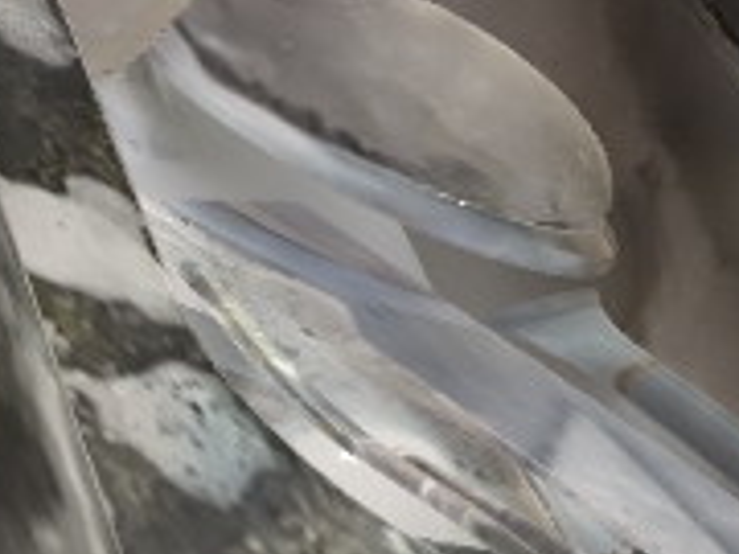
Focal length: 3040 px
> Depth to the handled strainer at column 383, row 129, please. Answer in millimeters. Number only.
869
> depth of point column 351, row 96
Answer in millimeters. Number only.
873
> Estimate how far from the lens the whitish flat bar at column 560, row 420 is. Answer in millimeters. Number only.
817
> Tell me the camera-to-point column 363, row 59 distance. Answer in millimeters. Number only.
884
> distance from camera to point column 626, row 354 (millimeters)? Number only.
872
